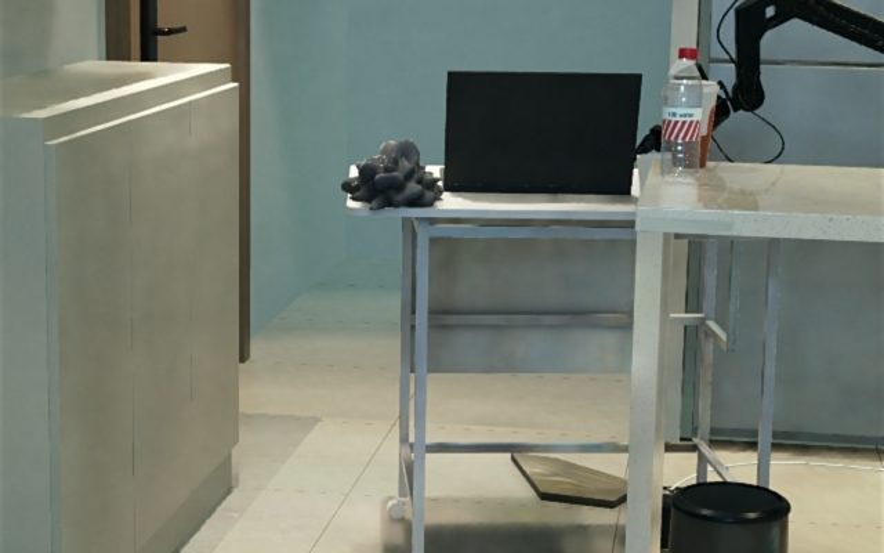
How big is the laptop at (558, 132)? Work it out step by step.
Actual size ≈ 35.9 cm
Edges: (445, 131), (636, 134)
Size in the image = √((636 - 445)² + (134 - 131)²) = 191 px
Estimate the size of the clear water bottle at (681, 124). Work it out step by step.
Actual size ≈ 19.7 cm
Edges: (679, 179), (684, 58)
Size in the image = √((684 - 679)² + (179 - 58)²) = 121 px
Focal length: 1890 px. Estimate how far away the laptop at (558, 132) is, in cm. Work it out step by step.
Depth = focal length · actual size / size in the image = 1890 · 35.9 / 191 = 355.2 cm
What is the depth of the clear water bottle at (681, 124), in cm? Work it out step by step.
Depth = focal length · actual size / size in the image = 1890 · 19.7 / 121 = 307.7 cm
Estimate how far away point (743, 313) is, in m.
4.593
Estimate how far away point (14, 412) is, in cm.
305.5
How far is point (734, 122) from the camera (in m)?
4.515
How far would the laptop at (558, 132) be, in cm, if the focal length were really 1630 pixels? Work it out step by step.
Depth = focal length · actual size / size in the image = 1630 · 35.9 / 191 = 306.4 cm
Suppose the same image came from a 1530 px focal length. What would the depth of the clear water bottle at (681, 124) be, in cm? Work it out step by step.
Depth = focal length · actual size / size in the image = 1530 · 19.7 / 121 = 249.1 cm
